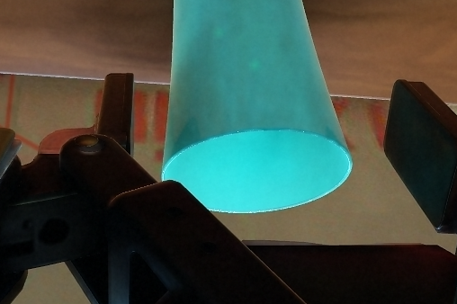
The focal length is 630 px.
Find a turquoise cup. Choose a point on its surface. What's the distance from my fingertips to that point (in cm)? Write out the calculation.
Where the fingertips would meet: pixel (257, 99), depth ≈ 17.3 cm
Turquoise cup: pixel (228, 28), depth ≈ 16.6 cm
Forward = object depth − fingertip depth = 16.6 − 17.3 = -0.7 cm
Right of the fingertips ≈ -0.9 cm
Down from the fingertips ≈ -1.9 cm
Total distance = √(forward² + right² + down²) = √((-0.7)² + (-0.9)² + (-1.9)²) = 2.2 cm
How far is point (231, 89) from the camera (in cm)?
15.3
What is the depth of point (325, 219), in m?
0.259
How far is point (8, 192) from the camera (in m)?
0.109
